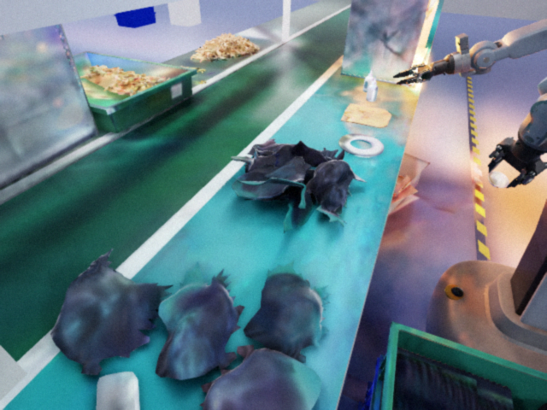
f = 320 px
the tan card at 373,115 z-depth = 1.18 m
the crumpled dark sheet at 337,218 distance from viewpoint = 0.69 m
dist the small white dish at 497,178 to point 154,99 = 1.04 m
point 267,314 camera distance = 0.50 m
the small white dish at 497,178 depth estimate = 0.75 m
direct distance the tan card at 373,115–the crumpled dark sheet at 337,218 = 0.64 m
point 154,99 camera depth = 1.11 m
